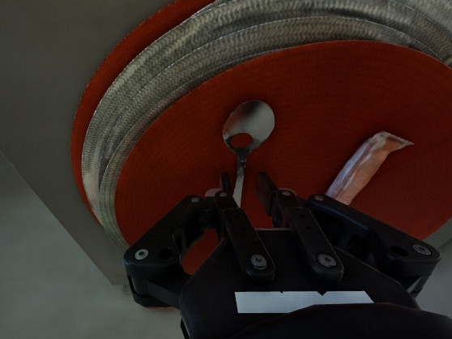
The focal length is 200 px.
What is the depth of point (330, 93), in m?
0.14
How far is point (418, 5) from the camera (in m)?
0.12
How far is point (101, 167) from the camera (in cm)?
17.5
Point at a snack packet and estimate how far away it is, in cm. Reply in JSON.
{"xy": [371, 159], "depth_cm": 16.4}
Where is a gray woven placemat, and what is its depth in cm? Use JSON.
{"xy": [275, 32], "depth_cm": 11.6}
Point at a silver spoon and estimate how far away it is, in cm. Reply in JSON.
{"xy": [243, 118], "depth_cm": 14.0}
